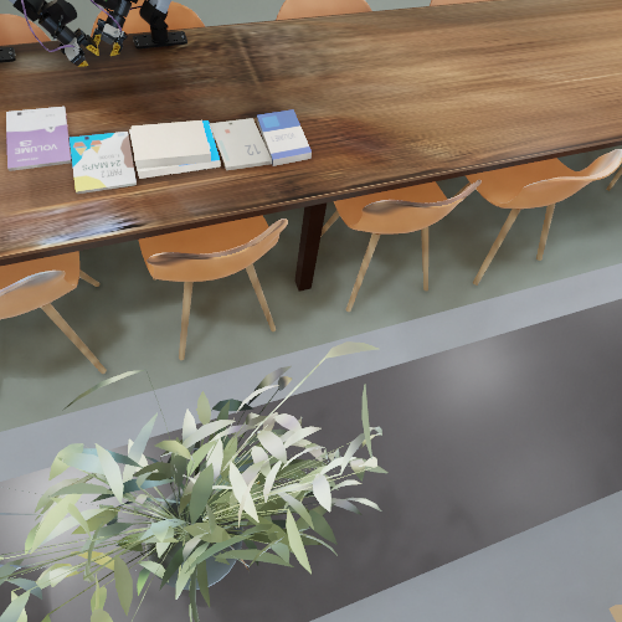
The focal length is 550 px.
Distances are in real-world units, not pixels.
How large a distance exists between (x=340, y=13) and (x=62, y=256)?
160.3cm

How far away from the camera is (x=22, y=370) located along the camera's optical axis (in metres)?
2.223

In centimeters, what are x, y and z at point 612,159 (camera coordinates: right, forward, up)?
(118.3, 208.1, 59.3)

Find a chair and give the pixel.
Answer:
(234, 253)

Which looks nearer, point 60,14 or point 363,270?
point 60,14

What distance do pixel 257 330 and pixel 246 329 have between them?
4.8 centimetres

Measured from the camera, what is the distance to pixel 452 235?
2755mm

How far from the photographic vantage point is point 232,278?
2.511m

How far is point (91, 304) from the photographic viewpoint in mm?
2385

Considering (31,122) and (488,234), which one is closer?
(31,122)

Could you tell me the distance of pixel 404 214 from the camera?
6.196ft

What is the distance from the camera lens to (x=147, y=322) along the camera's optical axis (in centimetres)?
237.0

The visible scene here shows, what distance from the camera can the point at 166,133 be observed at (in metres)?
1.787

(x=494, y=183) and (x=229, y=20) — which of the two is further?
(x=229, y=20)

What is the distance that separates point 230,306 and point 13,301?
952mm

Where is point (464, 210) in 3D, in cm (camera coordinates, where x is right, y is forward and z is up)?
(81.3, 284.3, 53.0)

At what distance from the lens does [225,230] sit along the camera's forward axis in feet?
6.872

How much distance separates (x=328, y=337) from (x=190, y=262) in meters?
0.893
